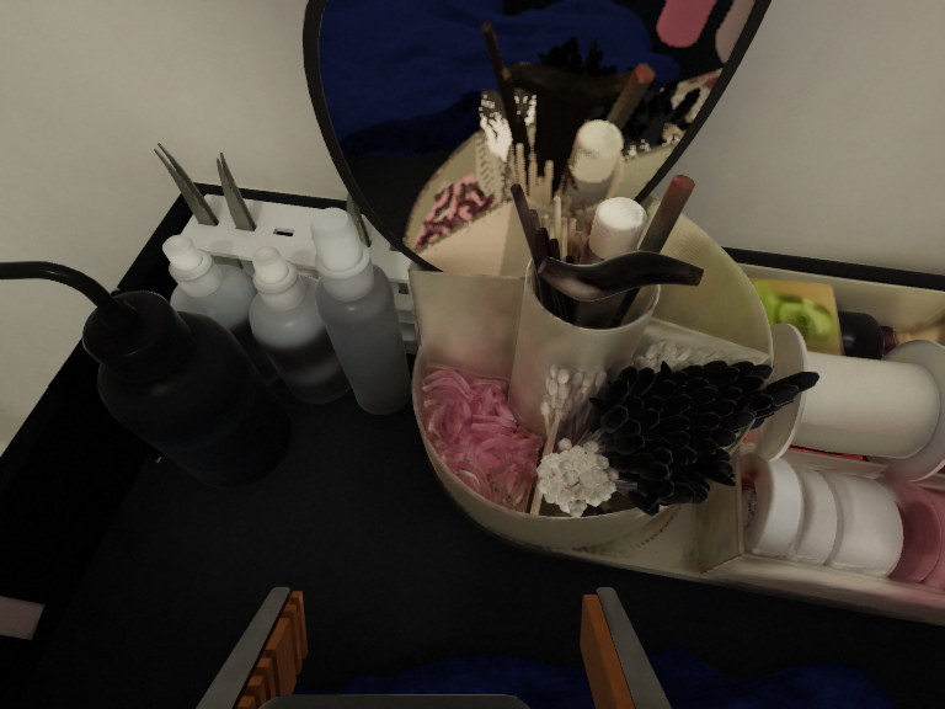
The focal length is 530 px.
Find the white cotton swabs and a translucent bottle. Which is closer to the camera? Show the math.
White cotton swabs: pixel (567, 467), depth ≈ 18.8 cm
Translucent bottle: pixel (377, 376), depth ≈ 26.9 cm
Depths: 18.8 < 26.9
Closer to the camera: white cotton swabs
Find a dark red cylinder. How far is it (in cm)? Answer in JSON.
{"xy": [678, 195], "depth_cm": 16.0}
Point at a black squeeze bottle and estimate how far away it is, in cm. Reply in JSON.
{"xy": [212, 428], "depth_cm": 23.1}
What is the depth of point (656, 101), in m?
0.162
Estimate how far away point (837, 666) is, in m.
0.235
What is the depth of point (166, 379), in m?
0.210
